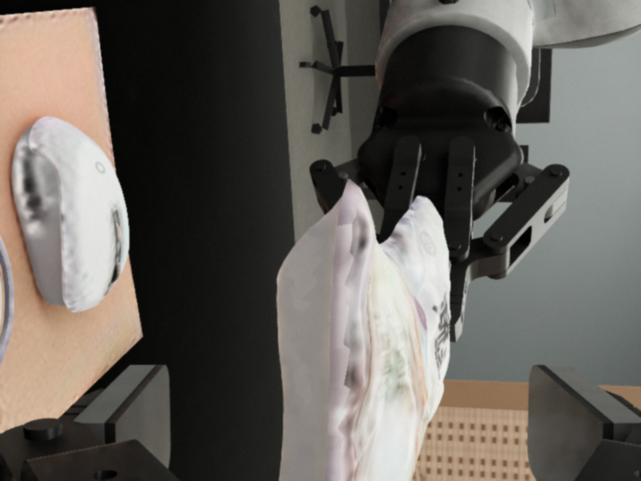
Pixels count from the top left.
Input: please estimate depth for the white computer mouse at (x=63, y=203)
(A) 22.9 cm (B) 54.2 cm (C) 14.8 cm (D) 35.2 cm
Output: D
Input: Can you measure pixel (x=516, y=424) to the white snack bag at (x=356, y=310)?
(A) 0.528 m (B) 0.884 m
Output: B
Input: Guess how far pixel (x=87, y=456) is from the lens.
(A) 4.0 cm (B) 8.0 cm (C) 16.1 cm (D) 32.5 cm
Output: B
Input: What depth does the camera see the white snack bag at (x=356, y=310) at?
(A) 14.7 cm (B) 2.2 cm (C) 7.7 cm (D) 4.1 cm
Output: A
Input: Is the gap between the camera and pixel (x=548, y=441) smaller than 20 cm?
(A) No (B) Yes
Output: B
